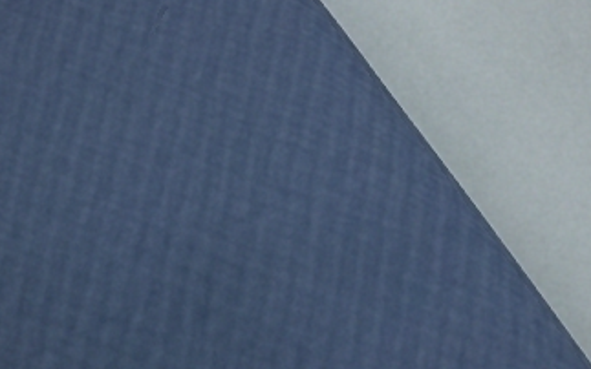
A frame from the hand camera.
Distance from the point at <483, 234> to the point at <83, 209>? Answer in metres.
0.087 m.
What depth does the camera see the point at <52, 179> at? Answer in metres.
0.270 m.
The point at <24, 44> is how far from the camera? Answer in metres.
0.287 m.
What's the camera depth reading for the point at <123, 103>? Answer in metres.
0.280 m.
Estimate depth: the point at <83, 209>. Answer in metres.
0.267 m.
Work out how far the point at <531, 225> is from the camera's viewpoint. Answer in metres.
0.320 m.
